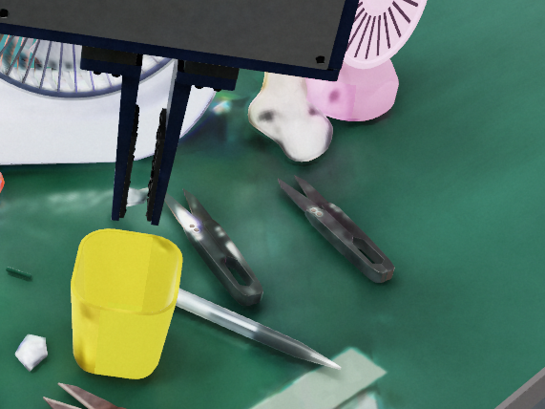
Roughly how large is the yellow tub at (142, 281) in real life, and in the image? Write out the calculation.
Actual size ≈ 7.6 cm
Edges: (111, 376), (132, 232)
Size in the image = √((132 − 111)² + (376 − 232)²) = 146 px
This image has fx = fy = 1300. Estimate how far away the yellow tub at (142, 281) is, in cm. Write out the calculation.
Distance from the camera = focal length × actual size ÷ size in the image = 1300 × 7.6 ÷ 146 = 67.7 cm
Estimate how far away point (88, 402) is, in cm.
65.9
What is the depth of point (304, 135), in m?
0.86
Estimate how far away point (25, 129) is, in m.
0.79
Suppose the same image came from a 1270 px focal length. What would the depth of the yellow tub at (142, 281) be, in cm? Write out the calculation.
Distance from the camera = focal length × actual size ÷ size in the image = 1270 × 7.6 ÷ 146 = 66.1 cm
